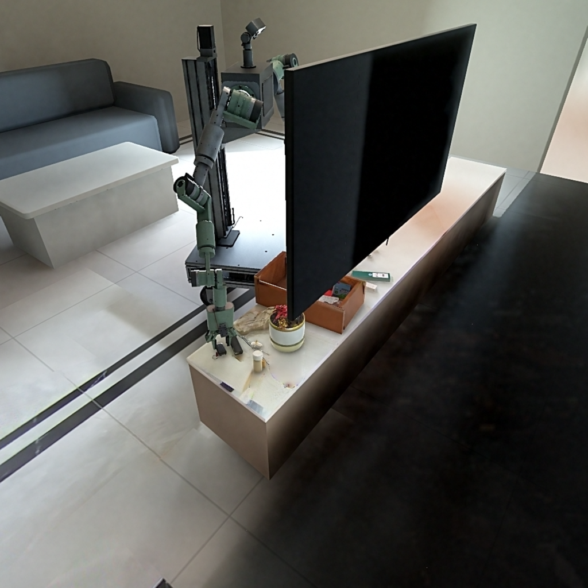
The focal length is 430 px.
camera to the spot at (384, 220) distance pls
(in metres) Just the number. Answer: 1.53
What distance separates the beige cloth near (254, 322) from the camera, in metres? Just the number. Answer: 1.82
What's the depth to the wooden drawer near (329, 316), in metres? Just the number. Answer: 1.77
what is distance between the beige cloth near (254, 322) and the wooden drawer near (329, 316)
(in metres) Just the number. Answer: 0.32
